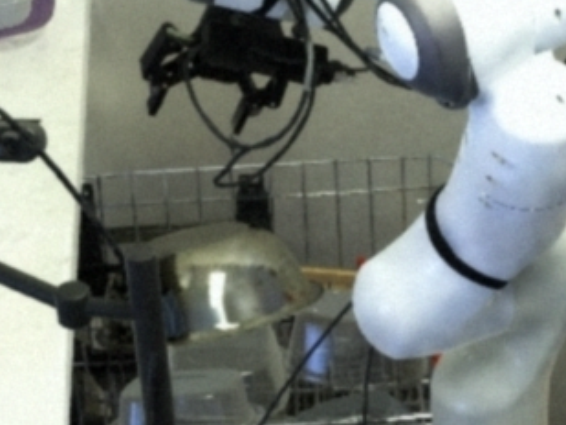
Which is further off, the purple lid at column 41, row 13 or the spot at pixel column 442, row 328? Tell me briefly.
The purple lid at column 41, row 13, I'd say.
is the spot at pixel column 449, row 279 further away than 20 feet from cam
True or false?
False.
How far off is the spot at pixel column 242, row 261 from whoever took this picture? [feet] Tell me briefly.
Roughly 12.0 feet from the viewpoint.
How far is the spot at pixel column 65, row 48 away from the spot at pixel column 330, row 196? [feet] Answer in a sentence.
The distance is about 1.6 feet.
